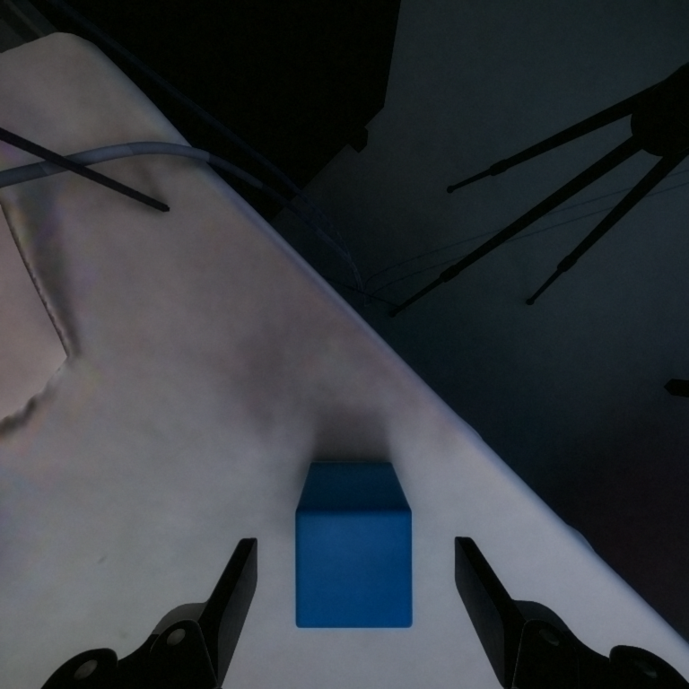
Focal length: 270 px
<question>How far off is the point at column 248, row 273 from whoever took this picture? Answer in a sentence.</question>
<answer>The distance between the camera and the point at column 248, row 273 comes out to 16.3 cm.</answer>
<question>Relative to where the hand is now, is the point at column 248, row 273 left or right? Answer in a sentence.</question>
<answer>Horizontally, the point at column 248, row 273 is offset from the gripper to the left.</answer>
<question>Relative to where the hand is now, is the point at column 16, row 350 left or right? Answer in a sentence.</question>
<answer>The point at column 16, row 350 is positioned to the gripper's left.</answer>
<question>Aligning with the point at column 145, row 250. Lateral correction? Vertical correction? Answer in a sentence.</question>
<answer>Before approaching the point at column 145, row 250, the arm must first move 12.6 cm to the left and 15.0 cm up.</answer>
